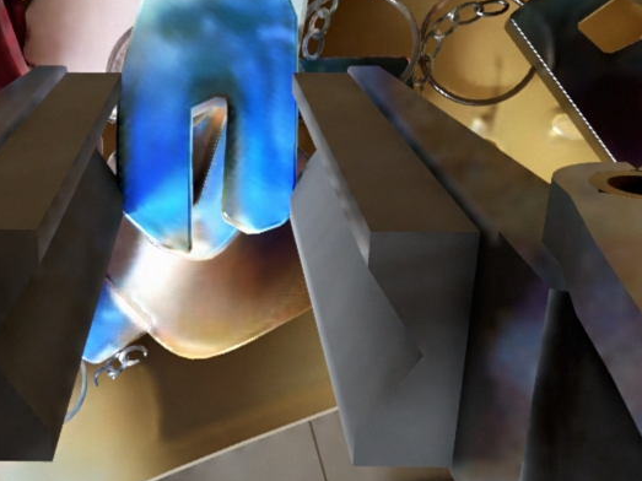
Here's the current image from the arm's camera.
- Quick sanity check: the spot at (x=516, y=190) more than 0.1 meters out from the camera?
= nope
